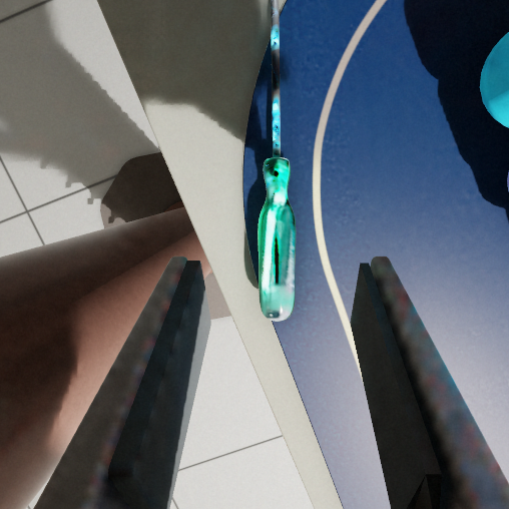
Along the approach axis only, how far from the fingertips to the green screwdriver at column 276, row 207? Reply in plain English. Along the tool axis, the green screwdriver at column 276, row 207 sits beyond the tool tip by 5.3 cm.
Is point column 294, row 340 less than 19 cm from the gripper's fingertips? Yes.
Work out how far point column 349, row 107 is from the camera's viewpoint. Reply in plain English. Looking through the camera, point column 349, row 107 is about 13.6 cm away.
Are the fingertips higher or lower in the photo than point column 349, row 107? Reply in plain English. The fingertips are lower in the photo.
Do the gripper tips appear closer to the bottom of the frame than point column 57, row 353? No.
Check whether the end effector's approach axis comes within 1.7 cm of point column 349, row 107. No.
